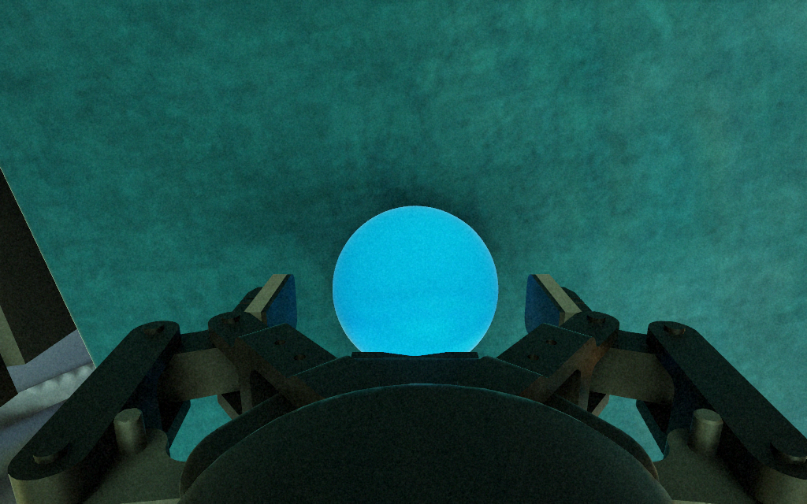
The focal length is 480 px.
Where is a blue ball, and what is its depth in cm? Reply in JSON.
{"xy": [410, 285], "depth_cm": 15.3}
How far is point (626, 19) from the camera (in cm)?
18.3
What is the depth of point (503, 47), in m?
0.186
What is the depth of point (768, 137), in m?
0.196
